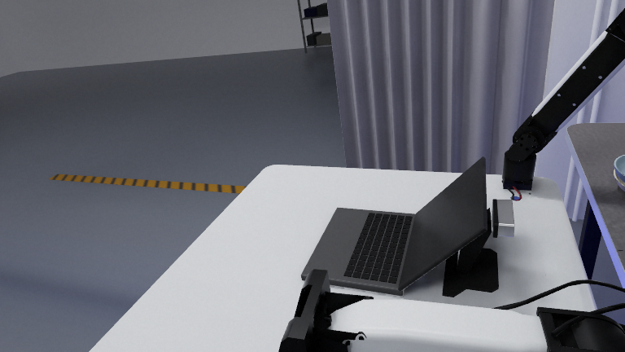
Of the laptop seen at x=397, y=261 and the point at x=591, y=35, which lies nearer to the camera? The laptop seen at x=397, y=261
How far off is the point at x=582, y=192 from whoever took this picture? About 183.4 centimeters
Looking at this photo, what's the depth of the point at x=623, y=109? About 163.6 centimeters
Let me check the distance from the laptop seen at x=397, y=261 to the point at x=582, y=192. About 157.9 centimeters
